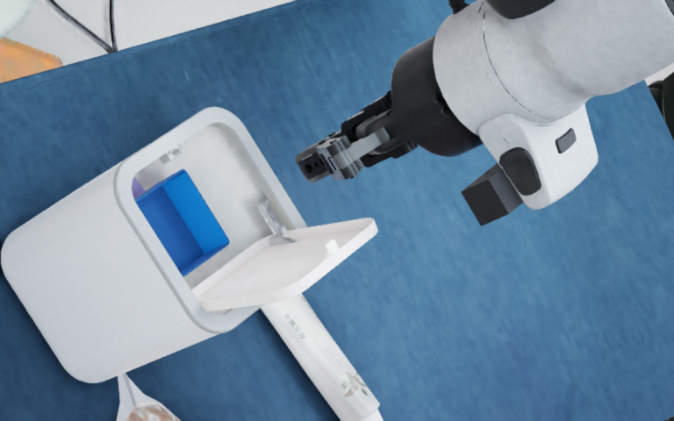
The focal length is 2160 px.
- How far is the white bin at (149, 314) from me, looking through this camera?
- The depth is 1.51 m.
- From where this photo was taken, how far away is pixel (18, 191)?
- Approximately 1.64 m.
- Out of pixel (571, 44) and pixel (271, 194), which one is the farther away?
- Pixel (271, 194) sits farther back.
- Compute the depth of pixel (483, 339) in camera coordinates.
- Its depth is about 1.91 m.
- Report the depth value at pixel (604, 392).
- That's 1.99 m.
